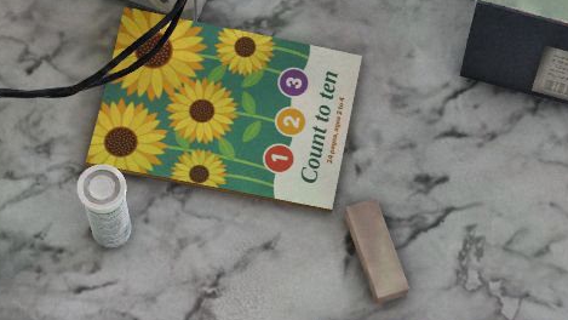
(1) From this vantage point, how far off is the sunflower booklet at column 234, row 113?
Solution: approx. 103 cm
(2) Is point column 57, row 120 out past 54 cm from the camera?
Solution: yep
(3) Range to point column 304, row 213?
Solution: approx. 101 cm
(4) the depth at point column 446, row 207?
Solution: approx. 101 cm
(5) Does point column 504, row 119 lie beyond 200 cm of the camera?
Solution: nope
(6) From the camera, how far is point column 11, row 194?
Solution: approx. 101 cm
